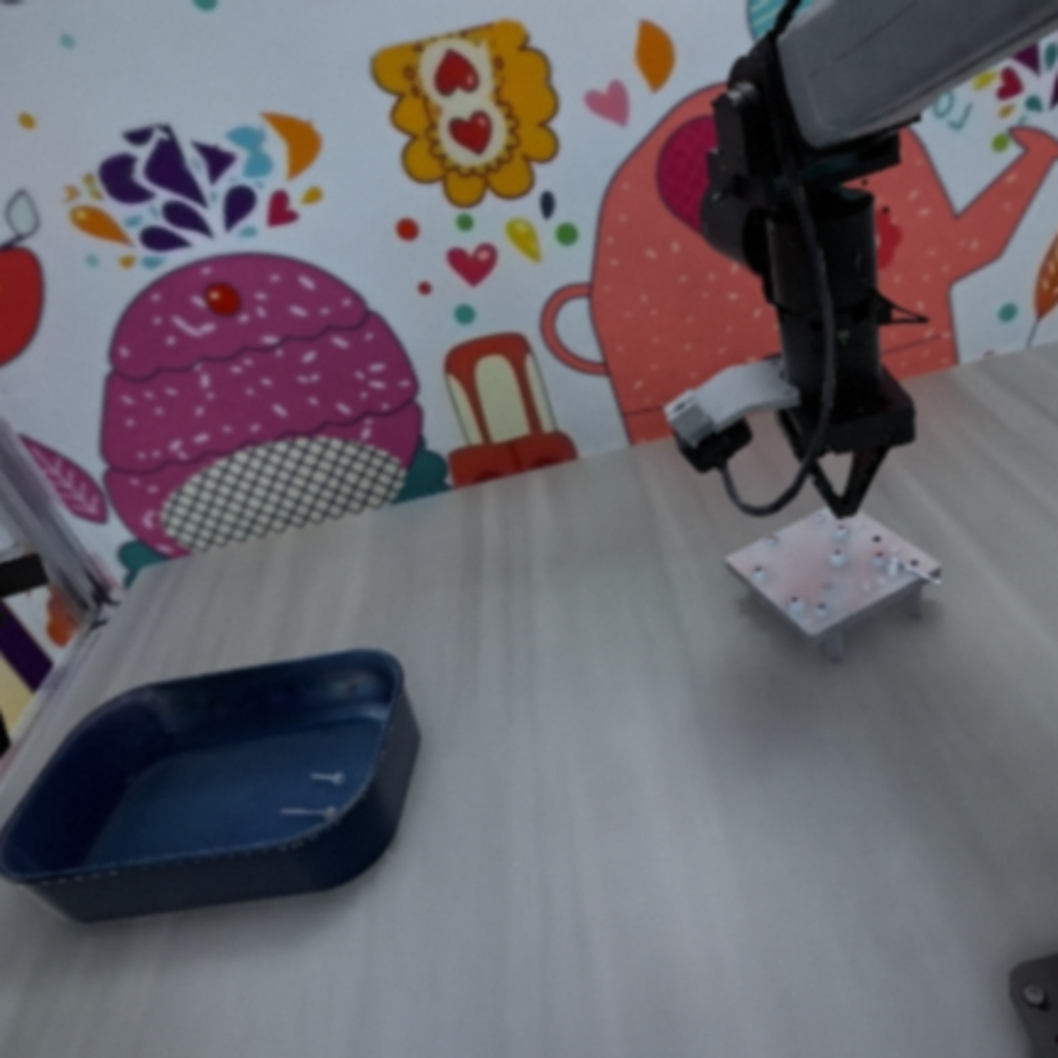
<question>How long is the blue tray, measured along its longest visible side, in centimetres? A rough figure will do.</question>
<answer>26</answer>
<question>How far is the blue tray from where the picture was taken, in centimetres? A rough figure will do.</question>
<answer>64</answer>
